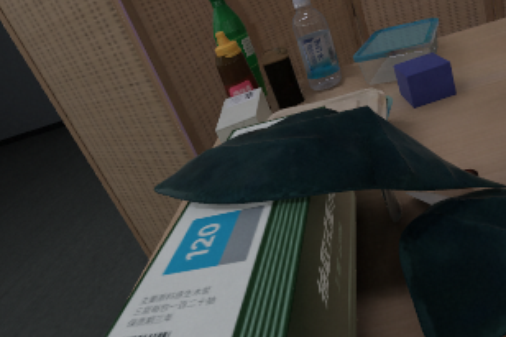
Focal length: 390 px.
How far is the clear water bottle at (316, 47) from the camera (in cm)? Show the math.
Physical size ≈ 15.4 cm
Opposite edges: (302, 0), (328, 87)
Apparent size = √((328 − 302)² + (87 − 0)²) = 91 px
Distance = focal length × physical size ÷ apparent size = 390 × 15.4 ÷ 91 = 66.0 cm
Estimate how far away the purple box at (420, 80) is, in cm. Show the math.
Physical size ≈ 7.1 cm
Opposite edges: (399, 88), (451, 70)
Apparent size = √((451 − 399)² + (88 − 70)²) = 55 px
Distance = focal length × physical size ÷ apparent size = 390 × 7.1 ÷ 55 = 50.3 cm
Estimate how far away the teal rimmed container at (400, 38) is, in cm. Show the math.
Physical size ≈ 12.2 cm
Opposite edges: (359, 48), (435, 31)
Apparent size = √((435 − 359)² + (48 − 31)²) = 78 px
Distance = focal length × physical size ÷ apparent size = 390 × 12.2 ÷ 78 = 61.0 cm
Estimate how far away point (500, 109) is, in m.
0.436
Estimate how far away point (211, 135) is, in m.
0.926
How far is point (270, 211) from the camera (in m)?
0.218
